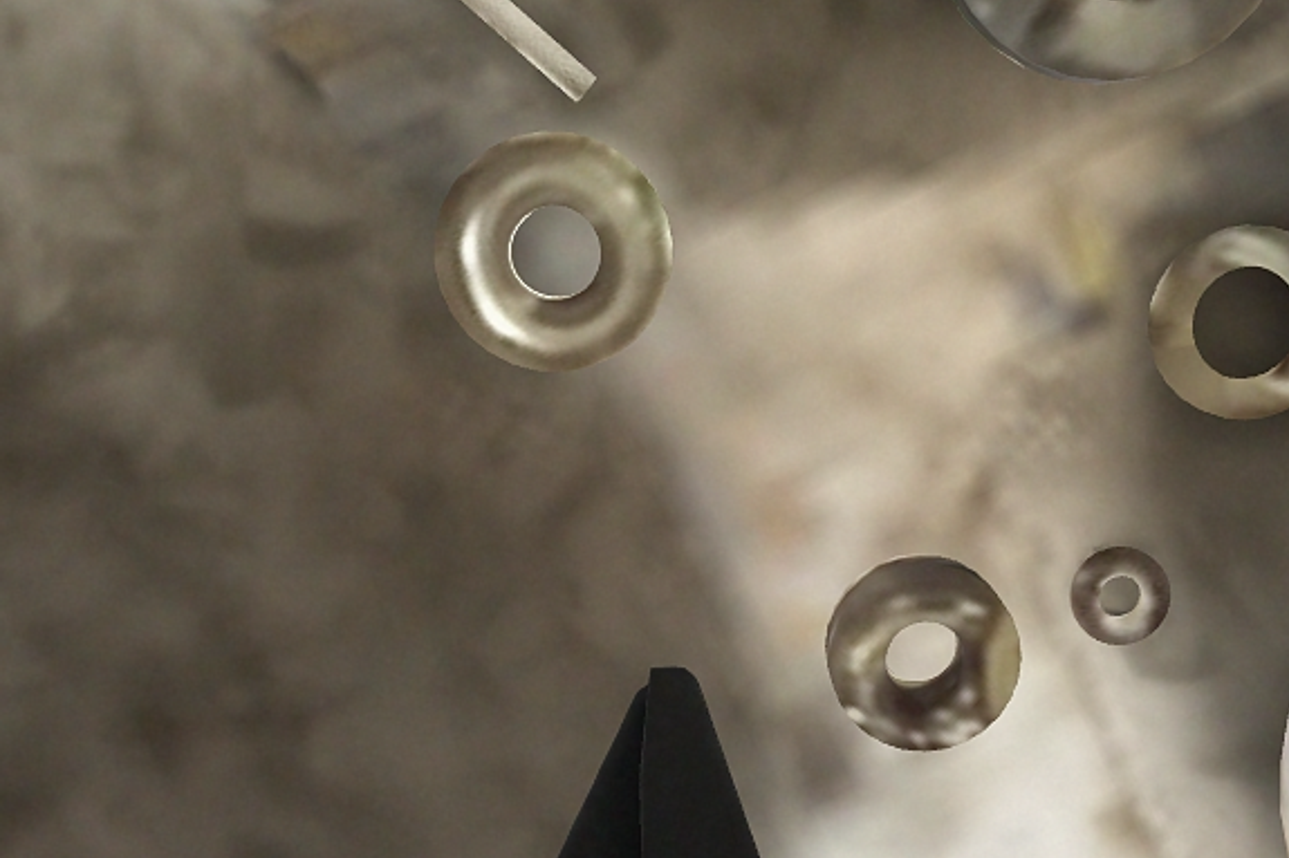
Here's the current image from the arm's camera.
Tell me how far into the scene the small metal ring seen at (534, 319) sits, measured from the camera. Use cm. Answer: About 27 centimeters
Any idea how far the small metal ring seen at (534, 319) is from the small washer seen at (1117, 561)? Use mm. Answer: About 112 millimeters
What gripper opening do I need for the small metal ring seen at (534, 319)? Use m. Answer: About 0.04 meters
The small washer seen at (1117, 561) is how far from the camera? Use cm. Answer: About 29 centimeters
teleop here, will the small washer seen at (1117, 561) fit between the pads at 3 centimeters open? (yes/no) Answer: Yes
